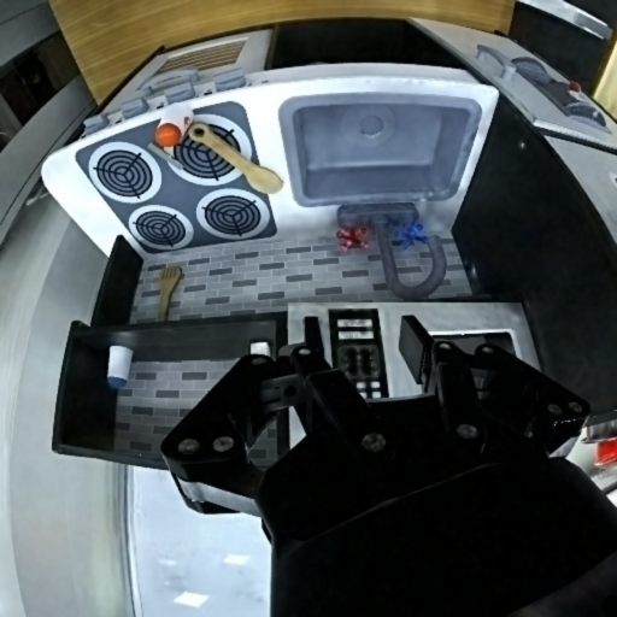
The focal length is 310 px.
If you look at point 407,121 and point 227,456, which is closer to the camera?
point 227,456

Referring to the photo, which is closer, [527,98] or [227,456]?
[227,456]

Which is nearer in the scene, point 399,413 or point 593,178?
point 399,413

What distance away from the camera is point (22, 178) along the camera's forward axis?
496 mm

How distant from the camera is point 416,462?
2.67 inches

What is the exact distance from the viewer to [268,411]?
0.118 metres

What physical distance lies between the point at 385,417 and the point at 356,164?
1.514 feet

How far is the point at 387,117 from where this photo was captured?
37.8 centimetres

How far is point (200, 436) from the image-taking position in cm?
7.6

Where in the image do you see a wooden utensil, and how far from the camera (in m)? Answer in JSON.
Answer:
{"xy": [257, 174], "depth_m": 0.383}

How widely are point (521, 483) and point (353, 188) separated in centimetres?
46.2

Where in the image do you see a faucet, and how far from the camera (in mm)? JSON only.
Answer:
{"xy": [429, 286], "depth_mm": 357}

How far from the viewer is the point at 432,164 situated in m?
0.447

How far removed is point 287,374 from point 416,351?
0.063m

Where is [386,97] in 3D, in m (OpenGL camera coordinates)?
(0.089, 0.241, -0.289)

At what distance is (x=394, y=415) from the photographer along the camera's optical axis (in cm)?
8.6

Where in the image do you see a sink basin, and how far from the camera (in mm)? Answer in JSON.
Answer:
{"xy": [406, 133], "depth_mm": 402}

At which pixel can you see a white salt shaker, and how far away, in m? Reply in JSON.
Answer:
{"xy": [165, 134], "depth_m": 0.263}

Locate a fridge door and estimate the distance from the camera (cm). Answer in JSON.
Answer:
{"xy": [556, 103], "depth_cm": 25.3}

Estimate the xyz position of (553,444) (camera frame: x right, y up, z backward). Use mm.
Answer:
(78, -43, -70)

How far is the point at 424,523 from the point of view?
31mm

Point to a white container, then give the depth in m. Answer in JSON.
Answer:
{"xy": [121, 374], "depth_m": 0.371}

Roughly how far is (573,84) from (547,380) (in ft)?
1.524
